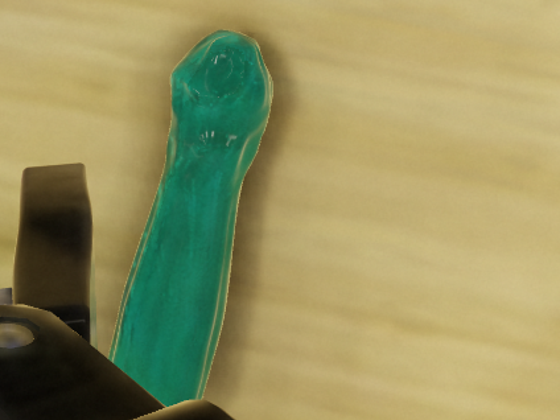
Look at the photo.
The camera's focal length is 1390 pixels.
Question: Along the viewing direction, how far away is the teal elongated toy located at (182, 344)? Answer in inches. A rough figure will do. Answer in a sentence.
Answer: The depth is 14 inches.

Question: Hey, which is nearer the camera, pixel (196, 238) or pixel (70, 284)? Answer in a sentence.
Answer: Pixel (70, 284) is the nearer one.

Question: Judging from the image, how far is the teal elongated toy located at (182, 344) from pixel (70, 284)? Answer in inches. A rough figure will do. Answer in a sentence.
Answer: I'd say 8 inches.

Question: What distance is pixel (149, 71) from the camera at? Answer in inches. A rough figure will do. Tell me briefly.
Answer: 14 inches from the camera.

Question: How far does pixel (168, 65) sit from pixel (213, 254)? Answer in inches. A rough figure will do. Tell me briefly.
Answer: About 2 inches apart.

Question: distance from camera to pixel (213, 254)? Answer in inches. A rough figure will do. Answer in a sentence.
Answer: The camera is 13 inches from pixel (213, 254).

